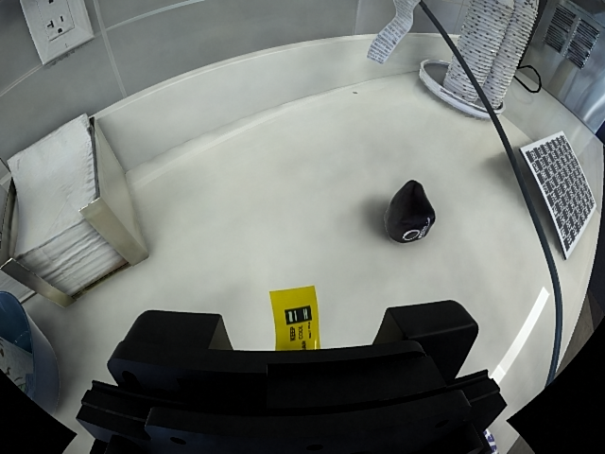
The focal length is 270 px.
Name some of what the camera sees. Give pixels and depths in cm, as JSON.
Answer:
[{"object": "napkin holder", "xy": [113, 206], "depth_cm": 21.3}, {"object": "rectangular board", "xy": [548, 158], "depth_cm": 34.5}, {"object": "yellow packet", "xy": [287, 305], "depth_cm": 16.8}, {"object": "dark cable", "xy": [557, 305], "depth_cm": 18.1}]

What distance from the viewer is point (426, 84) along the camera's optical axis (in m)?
0.503

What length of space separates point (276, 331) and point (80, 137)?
0.305 metres

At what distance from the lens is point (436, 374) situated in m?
0.037

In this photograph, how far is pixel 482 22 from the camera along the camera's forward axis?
32.5 cm

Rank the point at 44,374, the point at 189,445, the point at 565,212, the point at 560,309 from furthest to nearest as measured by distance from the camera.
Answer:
the point at 565,212
the point at 560,309
the point at 44,374
the point at 189,445

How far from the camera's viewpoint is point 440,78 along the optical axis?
20.65 inches

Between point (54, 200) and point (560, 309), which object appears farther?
point (54, 200)

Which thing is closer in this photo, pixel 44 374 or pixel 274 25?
pixel 44 374

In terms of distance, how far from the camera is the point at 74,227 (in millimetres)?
191

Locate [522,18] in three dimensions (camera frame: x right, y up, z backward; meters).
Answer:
(0.434, 0.412, -0.293)

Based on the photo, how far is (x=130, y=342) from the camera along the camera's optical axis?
0.132 feet

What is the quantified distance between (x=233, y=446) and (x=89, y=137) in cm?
34.3

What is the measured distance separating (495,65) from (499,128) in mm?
333

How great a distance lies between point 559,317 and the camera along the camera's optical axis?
176 millimetres

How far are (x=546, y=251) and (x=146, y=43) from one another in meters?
0.511

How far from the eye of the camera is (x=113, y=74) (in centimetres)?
24.3

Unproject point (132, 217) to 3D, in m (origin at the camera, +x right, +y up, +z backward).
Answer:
(-0.200, 0.012, -0.277)
